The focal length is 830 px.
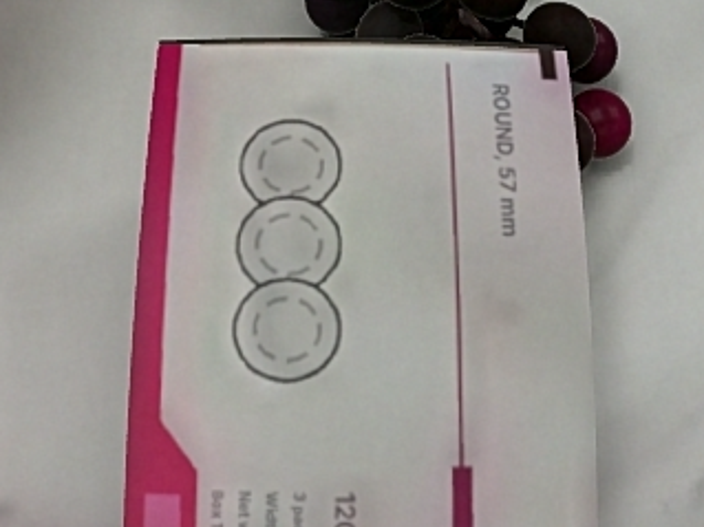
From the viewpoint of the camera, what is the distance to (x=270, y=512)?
0.411 feet

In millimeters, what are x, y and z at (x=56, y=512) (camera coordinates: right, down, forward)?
(-71, 59, 184)

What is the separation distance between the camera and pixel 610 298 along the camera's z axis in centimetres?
20.3

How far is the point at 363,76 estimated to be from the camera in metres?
0.148

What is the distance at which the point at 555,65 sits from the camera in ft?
0.492

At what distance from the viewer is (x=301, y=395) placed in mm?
131

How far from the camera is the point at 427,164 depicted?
5.64 inches

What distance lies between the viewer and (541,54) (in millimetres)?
151

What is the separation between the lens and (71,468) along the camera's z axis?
0.613ft

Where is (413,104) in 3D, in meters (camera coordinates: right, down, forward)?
(0.011, -0.028, 0.146)
